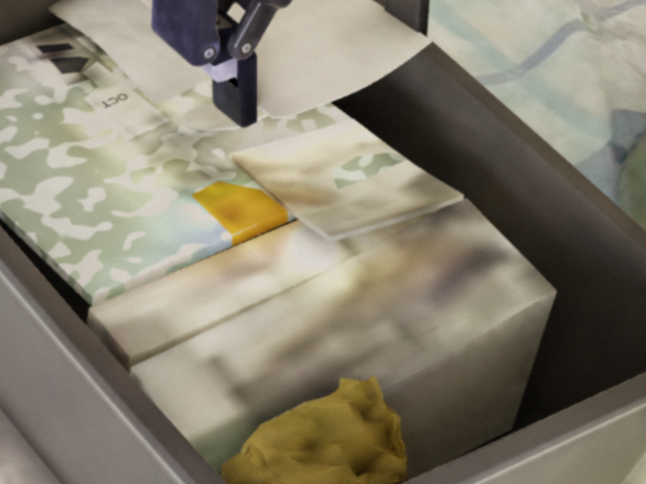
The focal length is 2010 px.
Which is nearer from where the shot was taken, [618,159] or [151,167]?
[151,167]

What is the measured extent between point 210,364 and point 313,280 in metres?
0.062

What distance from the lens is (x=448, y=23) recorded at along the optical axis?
3.661ft

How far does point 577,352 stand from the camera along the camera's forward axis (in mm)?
879

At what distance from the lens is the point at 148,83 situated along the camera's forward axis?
917 mm

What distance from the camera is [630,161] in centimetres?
101.3

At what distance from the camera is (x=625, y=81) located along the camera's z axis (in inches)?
42.93

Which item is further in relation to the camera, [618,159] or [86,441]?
[618,159]

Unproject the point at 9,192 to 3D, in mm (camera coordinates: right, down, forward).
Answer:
(-133, -21, 853)

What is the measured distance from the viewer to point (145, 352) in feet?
2.571

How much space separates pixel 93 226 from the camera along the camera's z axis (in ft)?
2.736

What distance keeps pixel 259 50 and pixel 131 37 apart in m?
0.129

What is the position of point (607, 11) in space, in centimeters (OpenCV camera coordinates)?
(16.2, -13.1, 114.3)

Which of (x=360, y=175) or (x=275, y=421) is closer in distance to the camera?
(x=275, y=421)

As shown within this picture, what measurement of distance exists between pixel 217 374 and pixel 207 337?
0.060 feet

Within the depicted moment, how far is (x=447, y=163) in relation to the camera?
0.917 meters

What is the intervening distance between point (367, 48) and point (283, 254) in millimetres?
92

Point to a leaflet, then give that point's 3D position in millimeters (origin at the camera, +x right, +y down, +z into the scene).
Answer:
(293, 165), at (-13, -33, 869)
